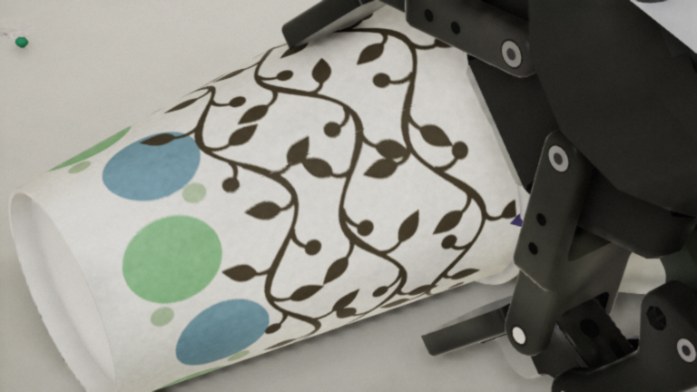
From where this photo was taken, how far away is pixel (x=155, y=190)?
Depth: 55.9 cm.
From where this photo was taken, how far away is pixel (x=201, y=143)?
Depth: 56.6 cm.
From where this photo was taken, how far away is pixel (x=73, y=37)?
Depth: 74.6 cm.
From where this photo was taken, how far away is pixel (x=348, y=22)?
Depth: 58.3 cm.
